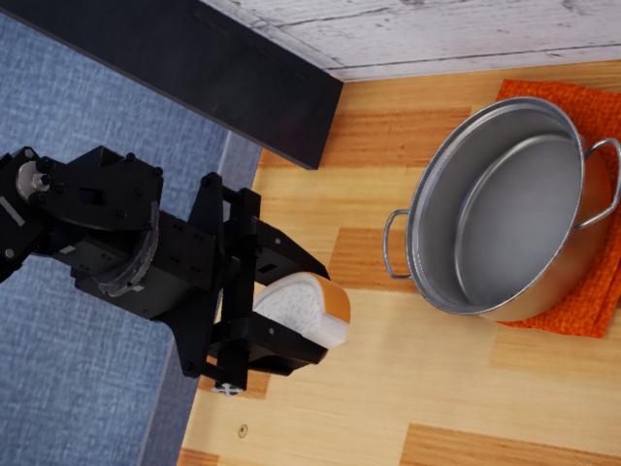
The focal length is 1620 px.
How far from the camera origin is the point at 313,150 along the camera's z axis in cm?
89.3

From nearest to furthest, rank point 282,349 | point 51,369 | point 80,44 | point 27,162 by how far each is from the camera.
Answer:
point 27,162 < point 282,349 < point 80,44 < point 51,369

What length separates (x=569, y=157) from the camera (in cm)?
74.3

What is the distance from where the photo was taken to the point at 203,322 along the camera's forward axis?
0.71 m

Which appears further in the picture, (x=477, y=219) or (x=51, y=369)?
(x=51, y=369)

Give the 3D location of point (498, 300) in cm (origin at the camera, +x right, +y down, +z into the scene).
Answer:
(8.6, 3.1, 74.4)

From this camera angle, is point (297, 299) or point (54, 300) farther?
point (54, 300)

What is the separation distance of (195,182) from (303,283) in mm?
182

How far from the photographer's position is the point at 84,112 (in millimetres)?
870

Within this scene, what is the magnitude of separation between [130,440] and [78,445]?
0.109ft

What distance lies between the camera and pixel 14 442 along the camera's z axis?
0.83 m

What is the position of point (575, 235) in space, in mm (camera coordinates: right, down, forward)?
(114, 1, 697)

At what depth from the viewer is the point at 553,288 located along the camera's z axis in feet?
2.32

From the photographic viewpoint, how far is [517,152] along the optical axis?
2.525ft

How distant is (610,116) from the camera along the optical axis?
0.74 meters

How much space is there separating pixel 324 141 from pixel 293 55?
5.1cm

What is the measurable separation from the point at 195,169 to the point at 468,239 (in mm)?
203
